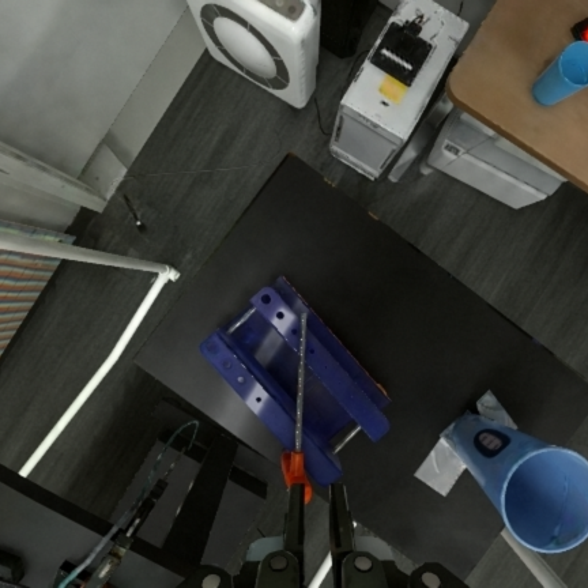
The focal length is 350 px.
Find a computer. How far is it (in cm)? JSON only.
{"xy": [381, 108], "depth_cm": 100.9}
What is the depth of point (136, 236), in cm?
136.5
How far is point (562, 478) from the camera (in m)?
0.335
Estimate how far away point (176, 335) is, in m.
0.419
